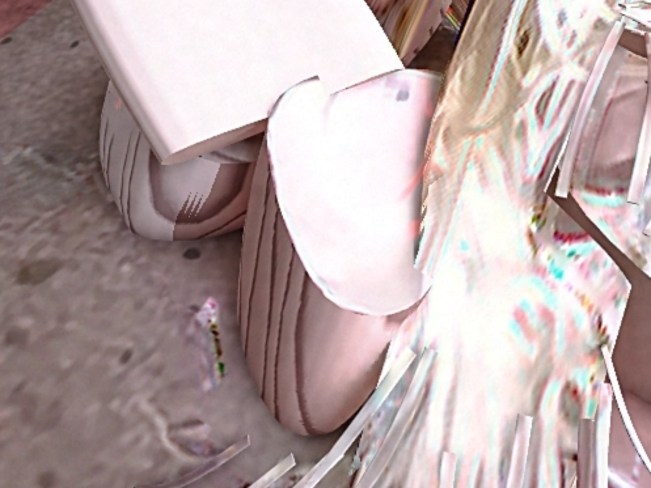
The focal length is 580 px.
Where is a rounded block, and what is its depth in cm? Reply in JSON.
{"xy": [300, 330], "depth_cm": 33.2}
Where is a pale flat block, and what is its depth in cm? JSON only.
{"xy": [156, 22], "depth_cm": 37.5}
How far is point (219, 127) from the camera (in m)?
0.359
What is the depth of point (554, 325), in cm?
31.8
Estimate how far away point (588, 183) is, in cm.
34.7
